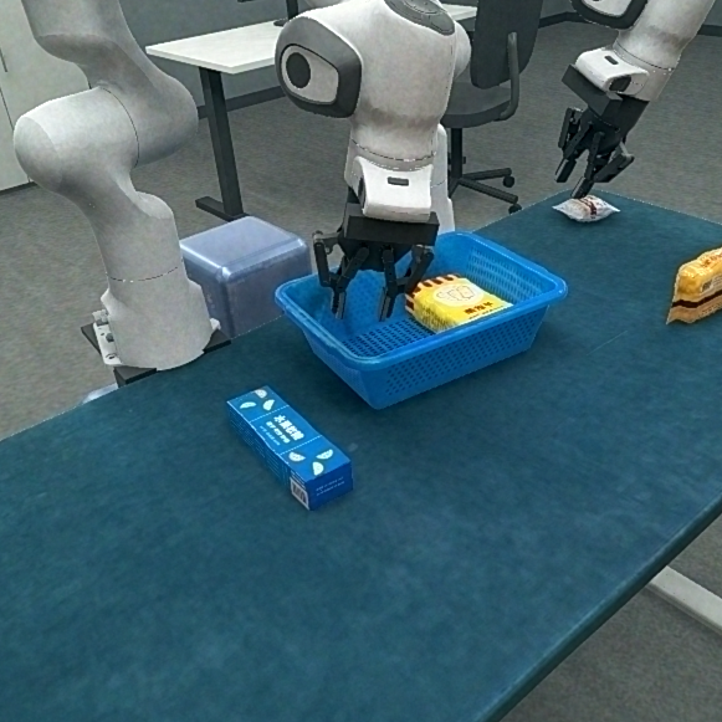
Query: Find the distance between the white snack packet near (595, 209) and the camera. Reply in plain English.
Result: Relative to the camera, the white snack packet near (595, 209) sits at a depth of 1.476 m.
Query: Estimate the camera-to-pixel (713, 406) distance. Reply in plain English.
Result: From the lens, pixel (713, 406) is about 0.985 m away.
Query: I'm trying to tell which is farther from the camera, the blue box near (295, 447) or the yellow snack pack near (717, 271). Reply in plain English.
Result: Between the blue box near (295, 447) and the yellow snack pack near (717, 271), the greater distance from the camera belongs to the yellow snack pack.
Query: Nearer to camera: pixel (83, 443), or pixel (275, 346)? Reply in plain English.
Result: Between pixel (83, 443) and pixel (275, 346), the one closer to the camera is pixel (83, 443).
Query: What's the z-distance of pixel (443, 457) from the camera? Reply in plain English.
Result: The camera is separated from pixel (443, 457) by 0.941 m.
